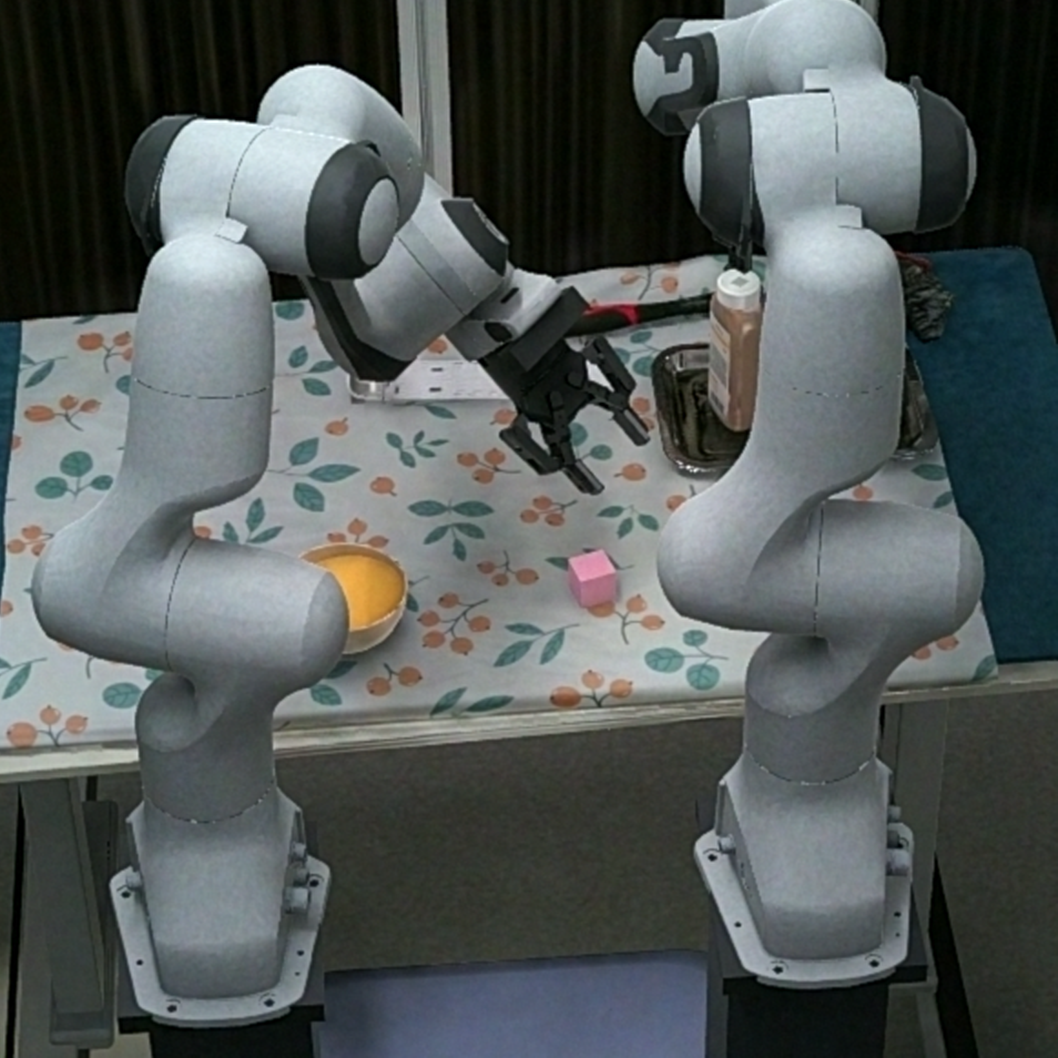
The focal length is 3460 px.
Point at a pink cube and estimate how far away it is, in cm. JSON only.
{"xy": [585, 578], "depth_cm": 319.3}
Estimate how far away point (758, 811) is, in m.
2.865
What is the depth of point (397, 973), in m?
3.398
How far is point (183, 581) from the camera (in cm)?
268.0
